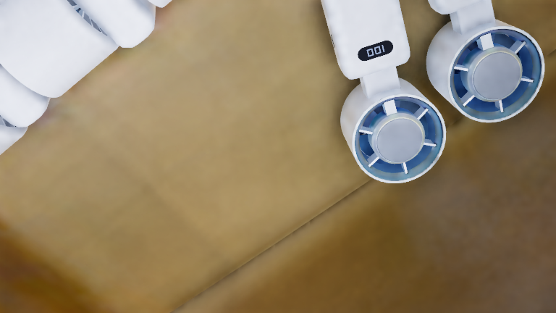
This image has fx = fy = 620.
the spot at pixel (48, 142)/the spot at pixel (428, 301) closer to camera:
the spot at pixel (428, 301)
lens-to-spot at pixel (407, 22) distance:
389 mm
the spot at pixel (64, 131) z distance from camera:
398 mm
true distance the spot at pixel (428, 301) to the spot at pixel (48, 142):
253 mm
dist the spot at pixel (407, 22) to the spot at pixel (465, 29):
43 mm
